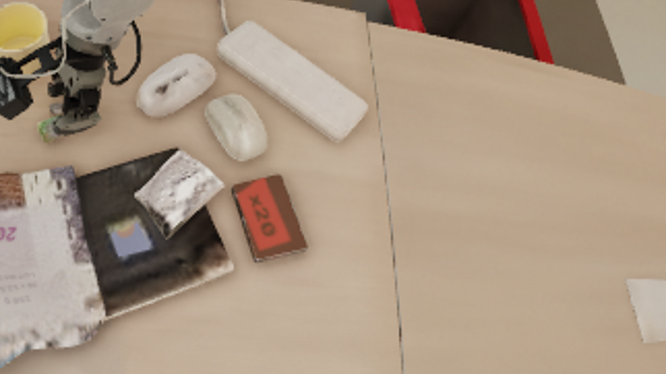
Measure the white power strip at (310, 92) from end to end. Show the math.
True span ≈ 24.0 cm
Edge pixels: (229, 33), (355, 125)
Apparent span = √((355 - 229)² + (125 - 33)²) = 156 px
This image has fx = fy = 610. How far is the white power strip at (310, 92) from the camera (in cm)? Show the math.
Distance from the camera = focal length × true span / apparent span = 610 × 24.0 / 156 = 93.8 cm
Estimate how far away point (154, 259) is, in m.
0.773
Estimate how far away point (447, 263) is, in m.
0.895
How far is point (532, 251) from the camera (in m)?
0.946
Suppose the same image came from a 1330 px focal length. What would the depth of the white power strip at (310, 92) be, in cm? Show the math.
Distance from the camera = focal length × true span / apparent span = 1330 × 24.0 / 156 = 204.6 cm
